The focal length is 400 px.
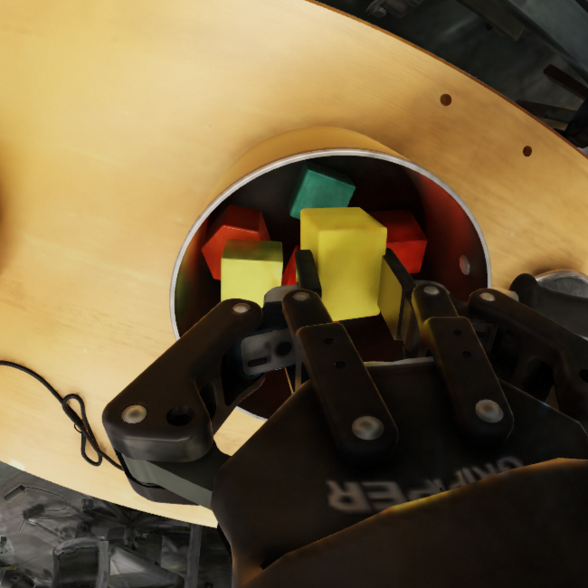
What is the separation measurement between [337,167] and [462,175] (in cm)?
9.3

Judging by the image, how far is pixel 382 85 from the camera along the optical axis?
0.228 meters

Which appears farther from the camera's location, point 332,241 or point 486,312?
point 332,241

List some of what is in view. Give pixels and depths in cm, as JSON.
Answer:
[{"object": "hexagonal block", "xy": [232, 216], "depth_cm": 24.0}]

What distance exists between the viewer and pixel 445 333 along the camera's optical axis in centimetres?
9.5

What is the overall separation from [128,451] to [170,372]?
0.022 m

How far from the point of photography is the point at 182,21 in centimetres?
20.0

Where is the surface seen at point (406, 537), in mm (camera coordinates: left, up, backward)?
(-12, -25, -35)

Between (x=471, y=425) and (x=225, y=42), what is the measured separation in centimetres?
24.1

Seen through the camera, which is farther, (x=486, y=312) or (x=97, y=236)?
(x=97, y=236)

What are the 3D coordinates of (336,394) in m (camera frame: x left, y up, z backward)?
(-0.009, -0.020, -0.077)

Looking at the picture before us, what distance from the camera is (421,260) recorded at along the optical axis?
250 mm

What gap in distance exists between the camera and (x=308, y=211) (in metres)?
0.163

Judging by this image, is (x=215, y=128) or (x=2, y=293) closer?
(x=215, y=128)

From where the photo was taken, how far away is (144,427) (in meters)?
0.074

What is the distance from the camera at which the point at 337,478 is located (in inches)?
2.62

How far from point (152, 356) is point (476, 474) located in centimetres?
30.8

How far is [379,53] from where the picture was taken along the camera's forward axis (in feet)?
0.711
